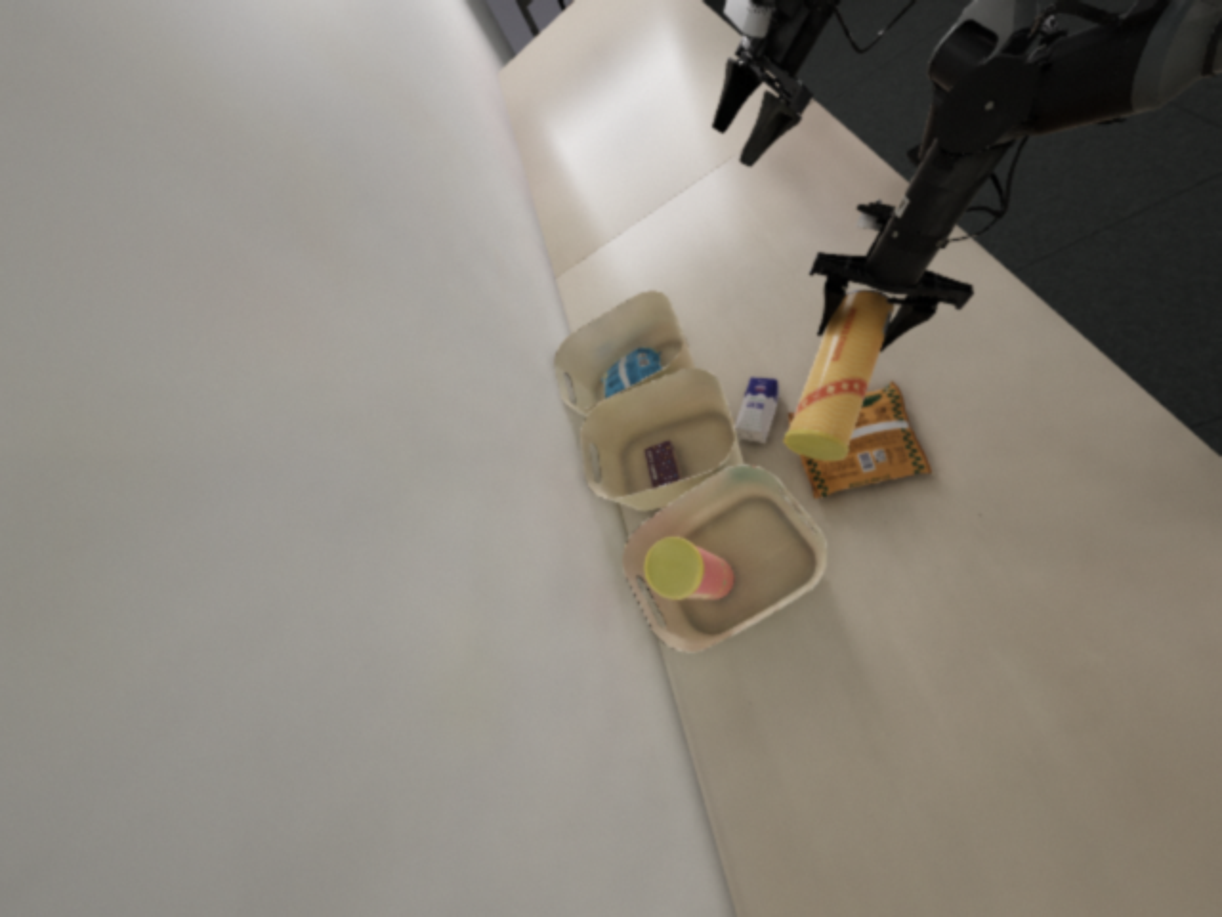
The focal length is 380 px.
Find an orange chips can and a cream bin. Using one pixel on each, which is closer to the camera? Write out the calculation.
Orange chips can: pixel (856, 331), depth: about 45.9 cm
Cream bin: pixel (652, 314), depth: about 73.5 cm
Comparison: 45.9 < 73.5
Answer: orange chips can
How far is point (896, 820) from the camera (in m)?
0.445
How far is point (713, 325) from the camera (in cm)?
77.0
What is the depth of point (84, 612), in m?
0.151
